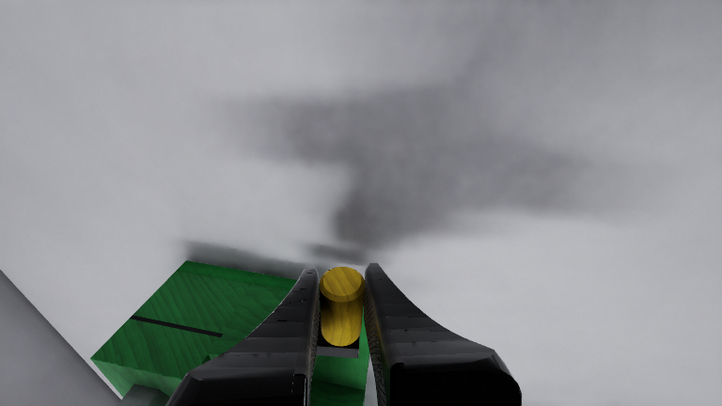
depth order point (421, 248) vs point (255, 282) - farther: point (255, 282)
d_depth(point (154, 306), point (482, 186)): 2.9 centimeters
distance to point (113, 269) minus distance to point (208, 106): 7.7 centimeters
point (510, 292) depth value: 14.5 centimeters
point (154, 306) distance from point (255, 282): 4.9 centimeters
